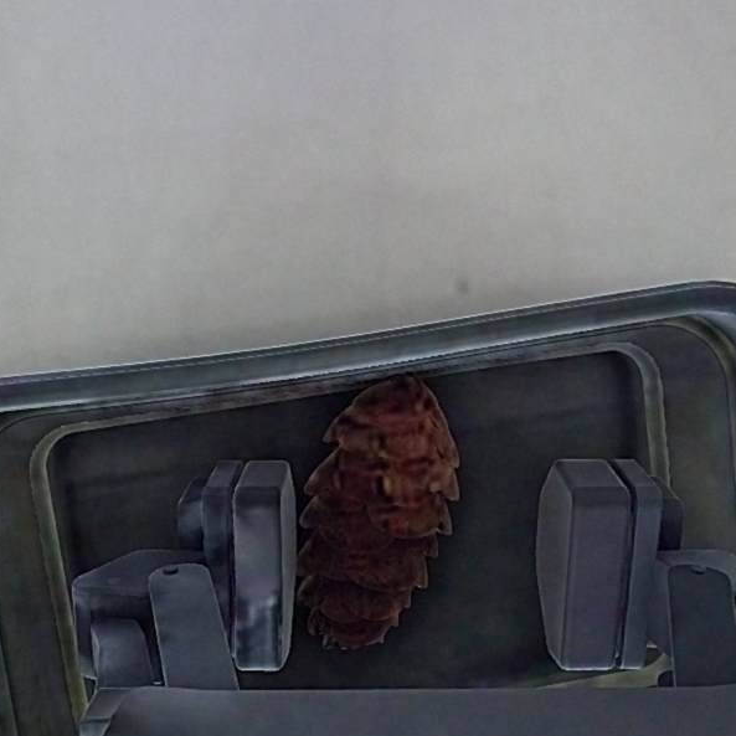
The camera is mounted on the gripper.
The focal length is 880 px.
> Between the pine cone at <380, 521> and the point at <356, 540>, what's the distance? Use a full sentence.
The actual distance between the pine cone at <380, 521> and the point at <356, 540> is close to 0.3 in.
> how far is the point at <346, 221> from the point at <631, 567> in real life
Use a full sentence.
Going straight from the point at <631, 567> to the point at <346, 221> covers 4.1 in.
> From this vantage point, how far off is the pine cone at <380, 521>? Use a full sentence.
The pine cone at <380, 521> is at a depth of 7.3 in.
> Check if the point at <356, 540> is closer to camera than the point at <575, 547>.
no
